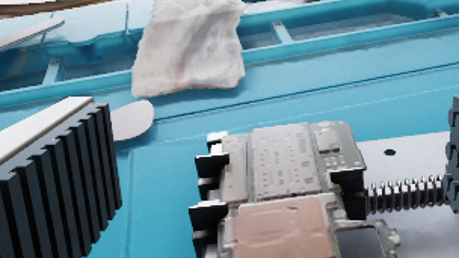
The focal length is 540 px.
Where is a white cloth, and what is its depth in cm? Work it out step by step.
Position in the image: (207, 47)
Opposite edges: (139, 46), (241, 46)
Apparent size = 241 - 139 = 102 px
Physical size ≈ 4.8 cm
Distance = focal length * physical size / apparent size = 540 * 4.8 / 102 = 25.4 cm
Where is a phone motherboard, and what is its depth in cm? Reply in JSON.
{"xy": [278, 251], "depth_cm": 12.0}
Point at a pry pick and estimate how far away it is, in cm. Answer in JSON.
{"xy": [139, 119], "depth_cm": 21.2}
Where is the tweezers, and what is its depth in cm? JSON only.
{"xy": [36, 29], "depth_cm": 26.1}
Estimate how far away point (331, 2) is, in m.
0.286
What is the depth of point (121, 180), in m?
0.187
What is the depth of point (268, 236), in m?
0.125
